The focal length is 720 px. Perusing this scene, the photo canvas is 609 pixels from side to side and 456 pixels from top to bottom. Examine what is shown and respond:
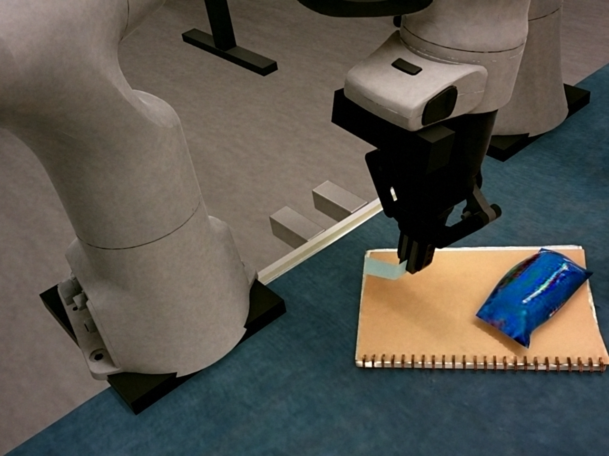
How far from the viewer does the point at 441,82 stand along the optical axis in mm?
472

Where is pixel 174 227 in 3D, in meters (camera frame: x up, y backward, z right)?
(0.001, -0.582, -0.104)

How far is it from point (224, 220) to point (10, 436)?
81.6 cm

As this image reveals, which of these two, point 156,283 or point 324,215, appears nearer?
point 156,283

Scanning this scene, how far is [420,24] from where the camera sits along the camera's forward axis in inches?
19.04

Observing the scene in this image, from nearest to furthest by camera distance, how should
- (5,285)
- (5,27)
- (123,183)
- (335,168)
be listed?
(5,27) → (123,183) → (5,285) → (335,168)

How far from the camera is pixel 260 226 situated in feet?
6.74

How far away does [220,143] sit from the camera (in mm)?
2453

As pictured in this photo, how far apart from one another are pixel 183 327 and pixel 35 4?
307mm

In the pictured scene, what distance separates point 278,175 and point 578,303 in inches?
64.92

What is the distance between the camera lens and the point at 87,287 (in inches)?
24.59

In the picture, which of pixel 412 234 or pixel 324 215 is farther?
pixel 324 215

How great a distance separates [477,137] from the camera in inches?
20.77

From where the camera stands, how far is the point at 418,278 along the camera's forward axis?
0.70m

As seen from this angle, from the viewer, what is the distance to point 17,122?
45.4 cm

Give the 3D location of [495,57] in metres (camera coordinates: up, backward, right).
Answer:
(0.113, -0.481, 0.127)

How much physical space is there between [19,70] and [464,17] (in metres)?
0.28
